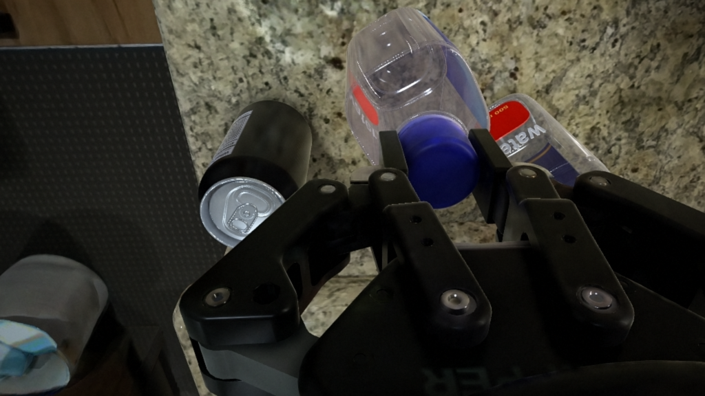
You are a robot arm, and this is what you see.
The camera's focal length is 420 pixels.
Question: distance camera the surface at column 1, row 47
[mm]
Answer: Approximately 1194 mm

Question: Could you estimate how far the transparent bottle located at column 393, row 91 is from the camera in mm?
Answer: Approximately 176 mm

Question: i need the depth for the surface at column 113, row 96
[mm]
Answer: Approximately 1280 mm

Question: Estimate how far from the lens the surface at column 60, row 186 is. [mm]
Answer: Approximately 1454 mm

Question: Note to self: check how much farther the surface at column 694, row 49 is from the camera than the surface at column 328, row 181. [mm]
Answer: Approximately 201 mm

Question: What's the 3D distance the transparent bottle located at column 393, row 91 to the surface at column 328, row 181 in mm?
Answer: Approximately 70 mm

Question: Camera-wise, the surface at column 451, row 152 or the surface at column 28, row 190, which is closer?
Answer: The surface at column 451, row 152

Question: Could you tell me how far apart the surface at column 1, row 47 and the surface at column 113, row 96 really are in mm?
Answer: Approximately 307 mm

